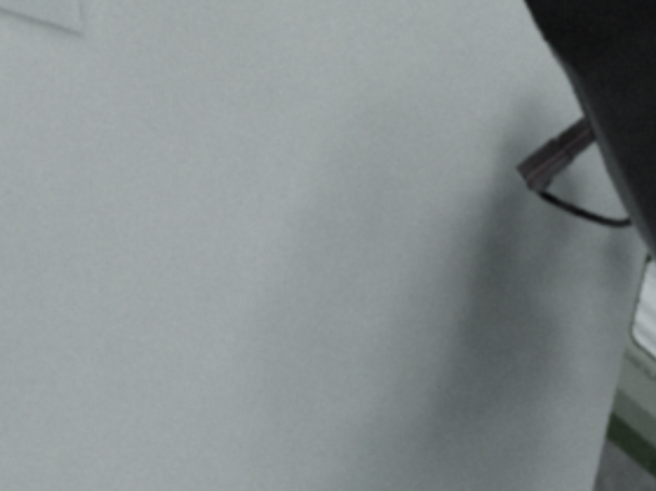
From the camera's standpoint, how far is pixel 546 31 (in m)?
0.55

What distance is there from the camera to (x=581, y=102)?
21.30 inches

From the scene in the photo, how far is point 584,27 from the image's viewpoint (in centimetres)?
54.1

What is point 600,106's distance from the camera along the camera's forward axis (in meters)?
0.53
